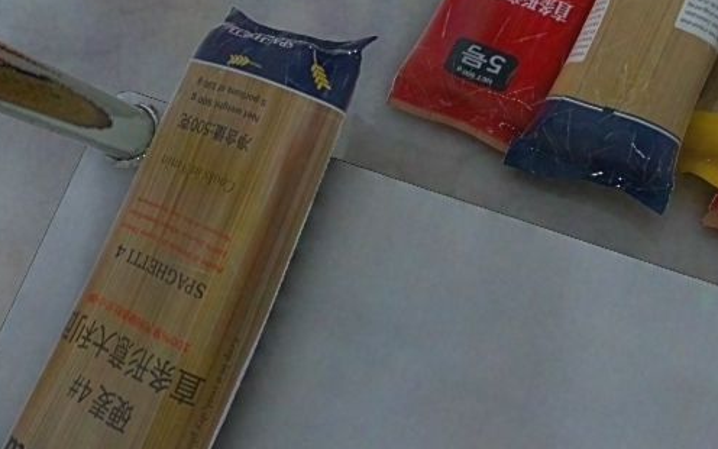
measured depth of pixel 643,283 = 0.244 m
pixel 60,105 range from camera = 0.289 m
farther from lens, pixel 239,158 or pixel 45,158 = pixel 45,158
